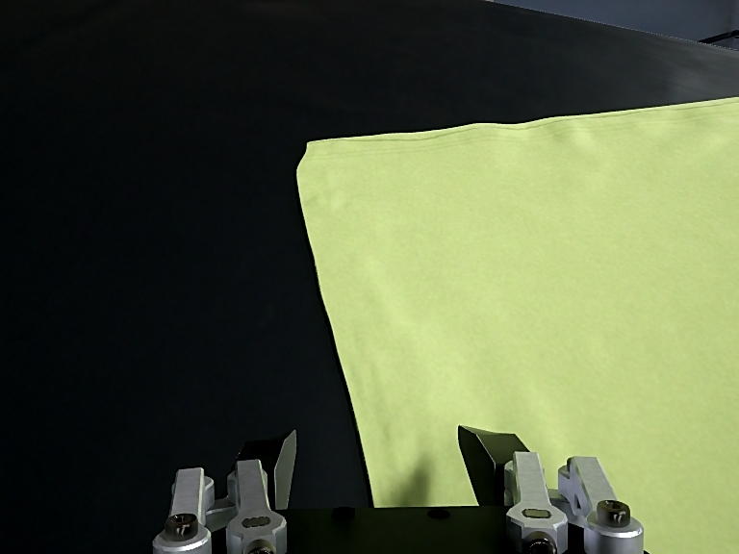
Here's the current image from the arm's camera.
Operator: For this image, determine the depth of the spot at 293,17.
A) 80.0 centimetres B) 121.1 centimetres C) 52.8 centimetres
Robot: C
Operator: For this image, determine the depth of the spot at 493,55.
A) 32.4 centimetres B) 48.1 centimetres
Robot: B
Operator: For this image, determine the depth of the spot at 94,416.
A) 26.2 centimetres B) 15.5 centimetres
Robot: A
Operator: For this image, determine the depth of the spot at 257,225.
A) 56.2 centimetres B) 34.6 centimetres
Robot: B
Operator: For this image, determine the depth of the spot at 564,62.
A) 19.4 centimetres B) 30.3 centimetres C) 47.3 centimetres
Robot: C
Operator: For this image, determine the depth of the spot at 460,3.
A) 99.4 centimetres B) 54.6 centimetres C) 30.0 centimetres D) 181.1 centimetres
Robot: B
